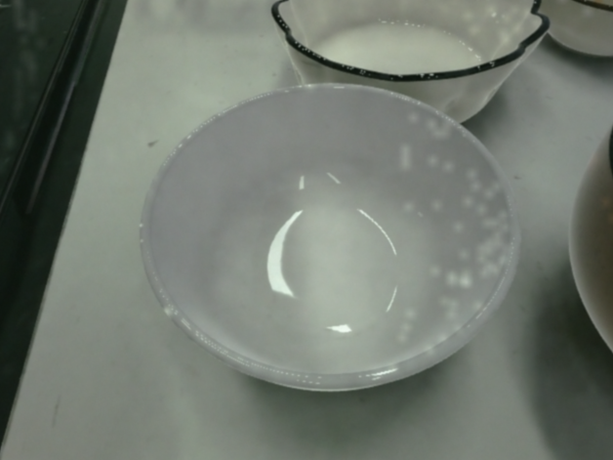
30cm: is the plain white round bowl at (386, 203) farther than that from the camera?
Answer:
no
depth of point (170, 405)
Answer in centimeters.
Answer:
13.0cm
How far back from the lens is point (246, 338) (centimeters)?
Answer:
12.4cm
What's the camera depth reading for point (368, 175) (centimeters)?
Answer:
16.2cm
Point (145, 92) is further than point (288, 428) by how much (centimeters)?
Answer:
11.3cm
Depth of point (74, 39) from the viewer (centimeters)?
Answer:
28.8cm
